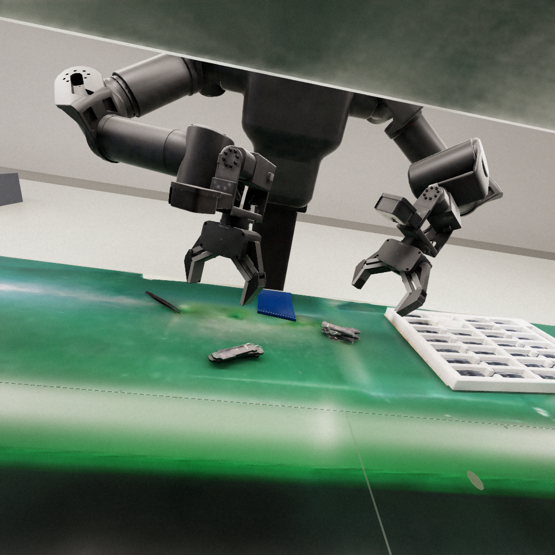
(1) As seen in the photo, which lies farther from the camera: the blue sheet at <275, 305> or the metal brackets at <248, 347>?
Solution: the blue sheet
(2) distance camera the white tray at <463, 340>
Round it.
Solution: approx. 0.66 metres
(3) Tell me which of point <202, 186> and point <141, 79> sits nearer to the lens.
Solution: point <202, 186>
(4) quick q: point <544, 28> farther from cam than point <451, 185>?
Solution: no
